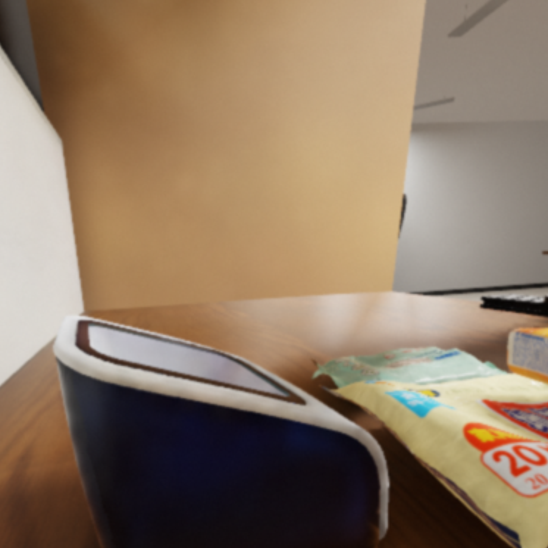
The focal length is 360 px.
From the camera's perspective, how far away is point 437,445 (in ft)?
0.52

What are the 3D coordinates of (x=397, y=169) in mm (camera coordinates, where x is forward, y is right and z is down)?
(1049, 249, -214)

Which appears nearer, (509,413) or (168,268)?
(509,413)

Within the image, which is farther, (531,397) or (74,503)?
(531,397)

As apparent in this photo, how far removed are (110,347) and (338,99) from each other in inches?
37.95

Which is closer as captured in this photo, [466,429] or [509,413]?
[466,429]

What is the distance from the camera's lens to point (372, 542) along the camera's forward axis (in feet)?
0.41

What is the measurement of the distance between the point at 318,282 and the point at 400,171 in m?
0.31

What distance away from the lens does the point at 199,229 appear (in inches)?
35.74

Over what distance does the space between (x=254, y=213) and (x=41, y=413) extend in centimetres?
77.0

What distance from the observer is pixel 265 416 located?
3.97 inches

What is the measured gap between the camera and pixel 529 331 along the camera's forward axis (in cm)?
21.7

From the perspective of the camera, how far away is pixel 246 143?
3.074ft

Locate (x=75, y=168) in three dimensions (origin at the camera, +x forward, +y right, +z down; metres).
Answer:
(0.799, -0.467, -0.231)

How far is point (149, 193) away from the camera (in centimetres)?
86.1

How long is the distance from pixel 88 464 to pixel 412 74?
1106 millimetres

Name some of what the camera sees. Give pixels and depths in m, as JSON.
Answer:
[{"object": "barcode scanner box", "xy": [152, 412], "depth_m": 0.084}]

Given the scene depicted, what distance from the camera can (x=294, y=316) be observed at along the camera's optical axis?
2.265 feet
